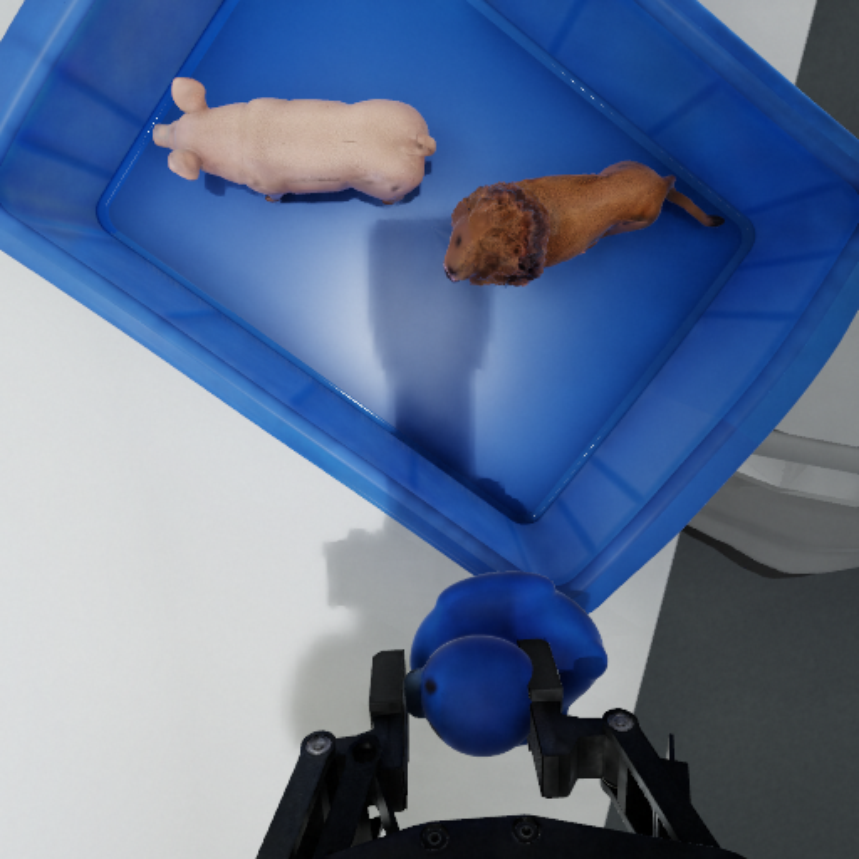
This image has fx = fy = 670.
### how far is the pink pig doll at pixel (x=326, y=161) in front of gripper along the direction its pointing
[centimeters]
~10.1 cm

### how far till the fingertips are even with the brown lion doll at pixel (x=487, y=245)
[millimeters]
~72 mm

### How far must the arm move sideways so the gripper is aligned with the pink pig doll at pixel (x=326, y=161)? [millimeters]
Left by 39 mm

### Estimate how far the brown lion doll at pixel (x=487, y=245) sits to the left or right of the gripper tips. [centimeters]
Right by 1.1 cm

